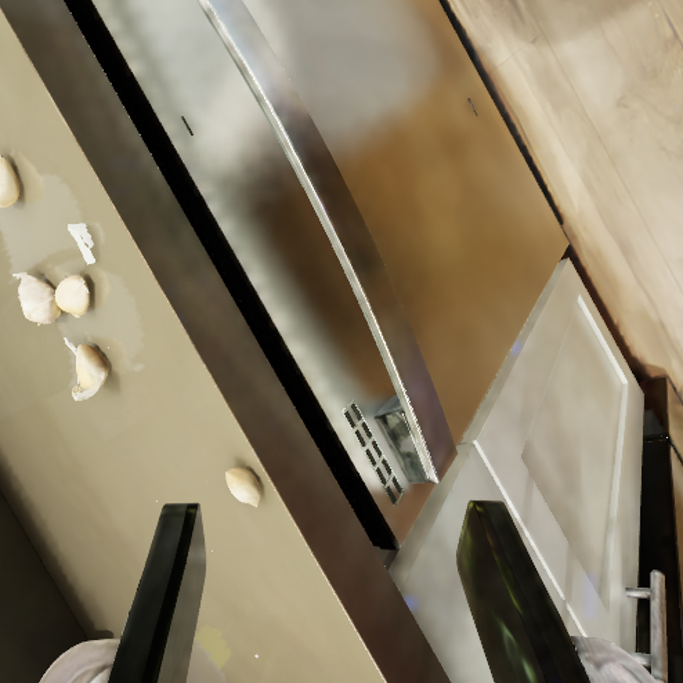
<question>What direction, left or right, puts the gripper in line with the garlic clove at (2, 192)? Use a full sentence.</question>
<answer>Aligning the TCP with the garlic clove at (2, 192) requires a shift to the left.</answer>
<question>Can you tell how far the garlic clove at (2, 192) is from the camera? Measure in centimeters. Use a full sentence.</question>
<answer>The camera is separated from the garlic clove at (2, 192) by 26.8 centimeters.</answer>
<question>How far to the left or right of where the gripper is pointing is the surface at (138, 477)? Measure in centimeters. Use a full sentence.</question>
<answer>The left/right gap between the gripper fingers and the surface at (138, 477) measures 12.6 centimeters left.</answer>
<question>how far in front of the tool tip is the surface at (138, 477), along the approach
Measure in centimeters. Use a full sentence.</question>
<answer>Looking down the gripper's axis, the fingertips are behind the surface at (138, 477) by 16.9 centimeters.</answer>
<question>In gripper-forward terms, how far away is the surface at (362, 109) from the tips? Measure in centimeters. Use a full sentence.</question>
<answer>The axial distance from the jaws to the surface at (362, 109) is 43.6 centimeters.</answer>
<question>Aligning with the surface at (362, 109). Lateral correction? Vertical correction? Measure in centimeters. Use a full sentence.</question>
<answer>Lining up the fingers on the surface at (362, 109) means moving them 5.9 centimeters right and 6.9 centimeters up.</answer>
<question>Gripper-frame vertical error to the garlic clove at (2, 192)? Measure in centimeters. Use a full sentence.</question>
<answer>Relative to where the jaws point in the wrist view, the garlic clove at (2, 192) is 3.3 centimeters up.</answer>
